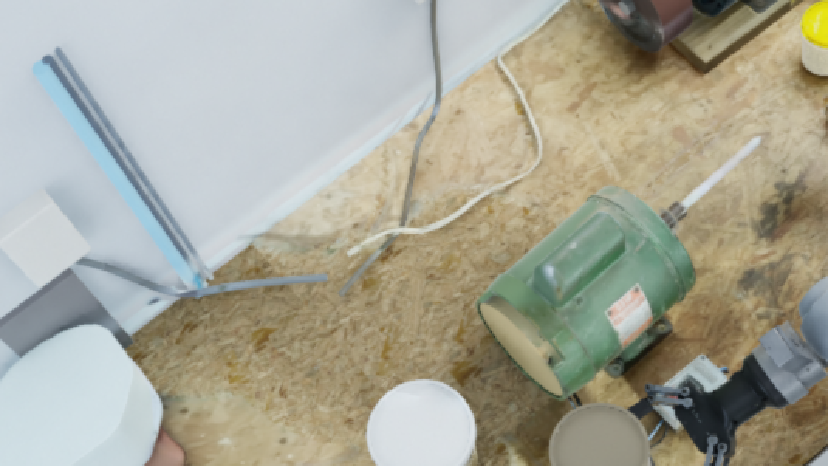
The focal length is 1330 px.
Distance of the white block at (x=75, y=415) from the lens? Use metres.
About 1.59 m
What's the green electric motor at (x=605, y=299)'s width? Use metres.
About 0.26 m
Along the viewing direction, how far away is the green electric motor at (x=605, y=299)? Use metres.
About 1.53 m
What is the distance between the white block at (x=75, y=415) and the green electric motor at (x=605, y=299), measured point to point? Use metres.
About 0.65 m
